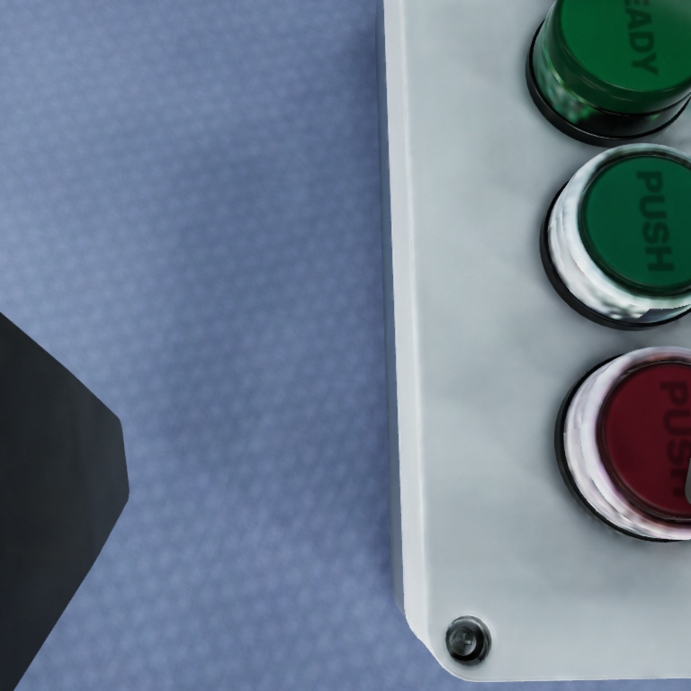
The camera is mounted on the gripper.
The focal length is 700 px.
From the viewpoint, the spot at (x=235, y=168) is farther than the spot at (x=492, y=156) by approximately 0.073 m.
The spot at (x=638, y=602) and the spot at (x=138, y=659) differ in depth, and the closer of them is the spot at (x=638, y=602).
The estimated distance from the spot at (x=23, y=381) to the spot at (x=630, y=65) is 0.101 m.
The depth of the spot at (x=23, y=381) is 0.064 m.
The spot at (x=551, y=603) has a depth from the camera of 0.106 m.
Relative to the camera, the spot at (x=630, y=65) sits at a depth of 0.112 m.
